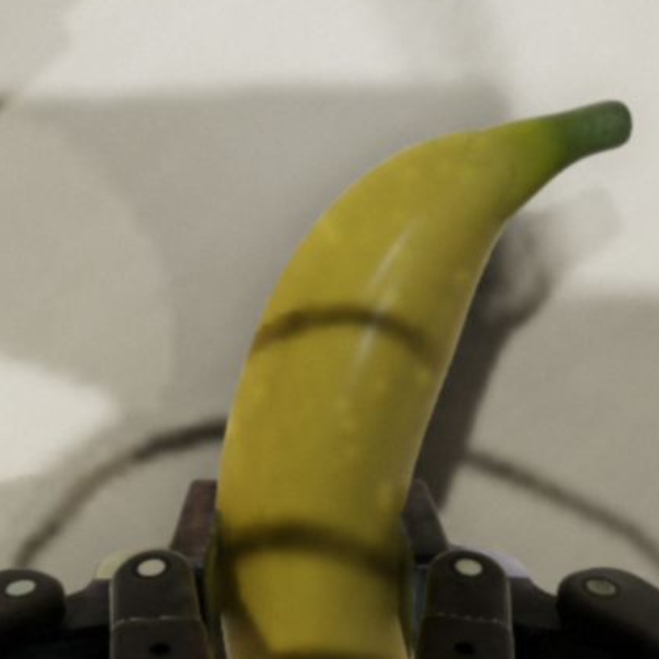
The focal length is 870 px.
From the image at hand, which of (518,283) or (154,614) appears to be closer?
(154,614)

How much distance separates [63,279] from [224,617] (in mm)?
78

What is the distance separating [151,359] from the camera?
18.9 centimetres

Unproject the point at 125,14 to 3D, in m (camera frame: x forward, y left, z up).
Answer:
(0.176, 0.042, 0.064)

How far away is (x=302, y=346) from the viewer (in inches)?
5.66

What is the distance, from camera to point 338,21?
0.582ft

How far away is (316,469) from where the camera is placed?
14.3 cm

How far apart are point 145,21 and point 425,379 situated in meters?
0.094

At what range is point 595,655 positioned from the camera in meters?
0.125

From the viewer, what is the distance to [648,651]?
115 millimetres

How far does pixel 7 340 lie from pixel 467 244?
10.4cm

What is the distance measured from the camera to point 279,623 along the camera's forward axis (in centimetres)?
15.1

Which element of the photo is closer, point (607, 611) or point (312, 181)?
point (607, 611)

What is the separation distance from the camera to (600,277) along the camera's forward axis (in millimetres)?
188

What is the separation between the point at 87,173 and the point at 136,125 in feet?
0.048

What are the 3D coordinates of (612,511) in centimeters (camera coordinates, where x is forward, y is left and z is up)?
(19.8, -6.4, -4.1)
